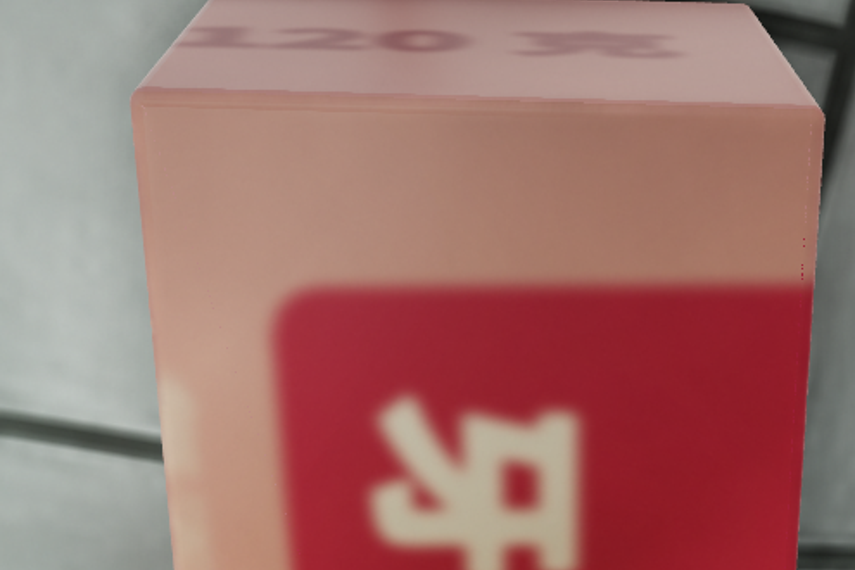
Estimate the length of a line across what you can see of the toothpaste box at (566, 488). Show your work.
Physical size ≈ 4.5 cm
Edges: (165, 488), (801, 488)
Size in the image = 801 - 165 = 636 px
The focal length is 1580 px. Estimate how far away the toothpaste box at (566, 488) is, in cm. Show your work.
Distance = focal length · physical size / size in the image = 1580 · 4.5 / 636 = 11.2 cm
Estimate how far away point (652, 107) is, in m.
0.101
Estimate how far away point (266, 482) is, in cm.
11.1
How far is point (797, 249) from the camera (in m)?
0.104
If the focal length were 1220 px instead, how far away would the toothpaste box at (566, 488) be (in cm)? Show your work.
Distance = focal length · physical size / size in the image = 1220 · 4.5 / 636 = 8.6 cm
